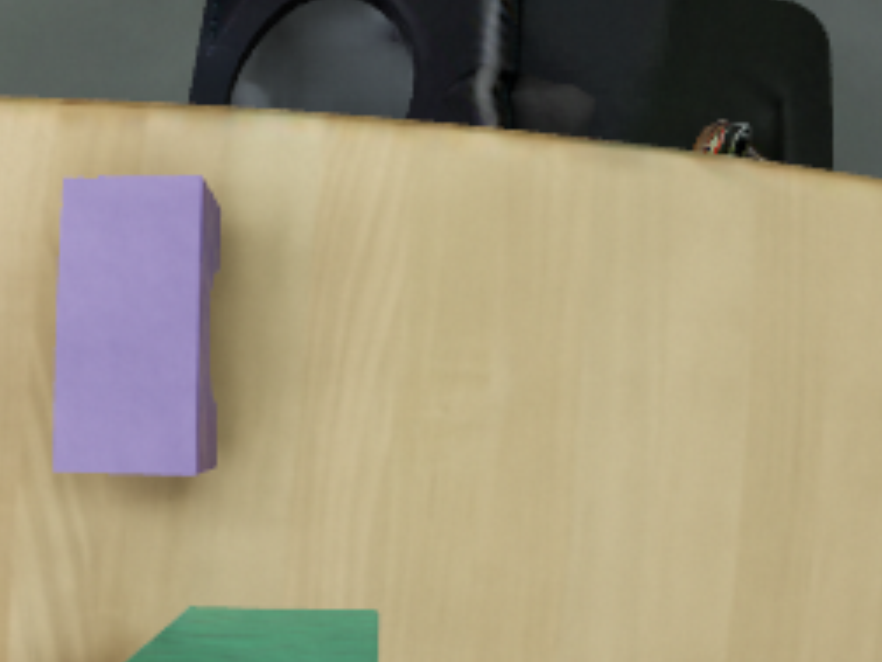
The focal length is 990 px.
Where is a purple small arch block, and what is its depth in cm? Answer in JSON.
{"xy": [134, 394], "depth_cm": 24.0}
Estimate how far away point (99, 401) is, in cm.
24.0
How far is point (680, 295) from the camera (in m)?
0.281
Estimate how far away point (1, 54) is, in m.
1.311
